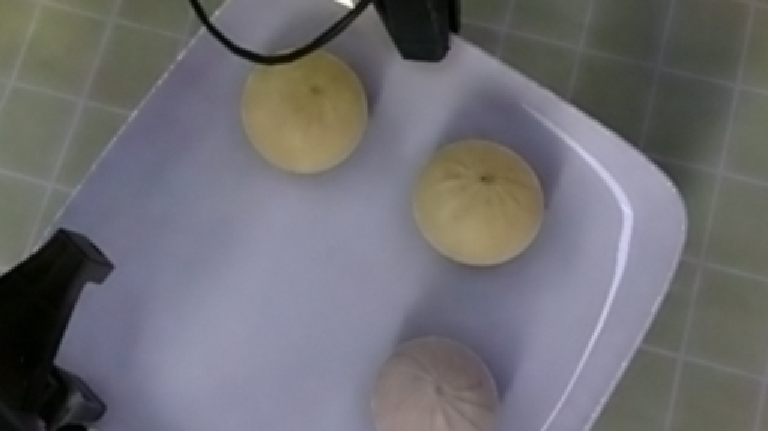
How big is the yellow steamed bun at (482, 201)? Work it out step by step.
Physical span ≈ 5.4 cm
Edge pixels: (413, 201), (542, 201)
Span in the image = 542 - 413 = 129 px
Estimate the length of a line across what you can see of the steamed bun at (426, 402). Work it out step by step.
Physical span ≈ 5.1 cm
Edge pixels: (372, 410), (497, 392)
Span in the image = √((497 - 372)² + (410 - 392)²) = 126 px
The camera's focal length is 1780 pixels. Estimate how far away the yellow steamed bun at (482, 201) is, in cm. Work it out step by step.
Depth = focal length × physical span / span in the image = 1780 × 5.4 / 129 = 74.5 cm
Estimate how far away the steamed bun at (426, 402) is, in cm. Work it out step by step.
Depth = focal length × physical span / span in the image = 1780 × 5.1 / 126 = 72.0 cm
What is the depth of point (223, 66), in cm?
81.1
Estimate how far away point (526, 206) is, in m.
0.745
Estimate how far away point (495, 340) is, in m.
0.757
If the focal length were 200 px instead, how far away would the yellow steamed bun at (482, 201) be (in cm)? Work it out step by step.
Depth = focal length × physical span / span in the image = 200 × 5.4 / 129 = 8.4 cm
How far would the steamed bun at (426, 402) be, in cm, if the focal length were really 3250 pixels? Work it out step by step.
Depth = focal length × physical span / span in the image = 3250 × 5.1 / 126 = 131.5 cm
